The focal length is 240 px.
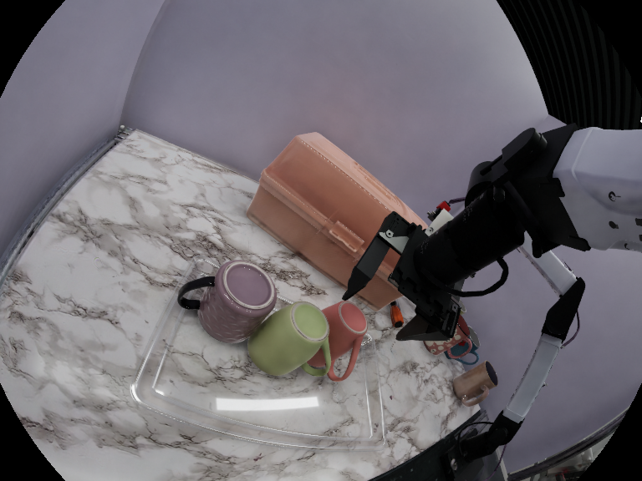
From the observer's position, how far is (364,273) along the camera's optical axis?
0.239 metres

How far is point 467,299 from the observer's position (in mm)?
772

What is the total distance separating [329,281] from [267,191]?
242mm

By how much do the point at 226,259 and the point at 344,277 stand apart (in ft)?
0.854

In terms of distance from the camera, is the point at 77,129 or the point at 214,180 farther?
the point at 214,180

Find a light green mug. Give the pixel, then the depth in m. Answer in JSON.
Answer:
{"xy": [278, 340], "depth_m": 0.266}

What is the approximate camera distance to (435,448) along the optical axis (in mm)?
339

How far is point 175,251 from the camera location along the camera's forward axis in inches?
13.41

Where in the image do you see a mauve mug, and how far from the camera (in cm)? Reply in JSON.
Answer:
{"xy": [242, 289], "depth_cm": 27.5}

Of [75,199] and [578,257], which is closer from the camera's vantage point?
[75,199]

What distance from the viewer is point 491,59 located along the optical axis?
0.475 m

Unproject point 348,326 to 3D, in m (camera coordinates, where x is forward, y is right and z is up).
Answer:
(0.314, 0.037, -0.118)

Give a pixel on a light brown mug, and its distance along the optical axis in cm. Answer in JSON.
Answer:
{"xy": [476, 386], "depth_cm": 47.0}

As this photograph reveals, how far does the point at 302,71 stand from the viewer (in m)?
0.487

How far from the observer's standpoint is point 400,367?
475mm

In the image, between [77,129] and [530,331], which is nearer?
[77,129]

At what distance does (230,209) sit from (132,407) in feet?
1.389

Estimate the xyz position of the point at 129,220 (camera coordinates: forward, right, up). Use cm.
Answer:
(31.1, -31.4, 3.2)

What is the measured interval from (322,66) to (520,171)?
0.541 metres

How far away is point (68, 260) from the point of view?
198 millimetres
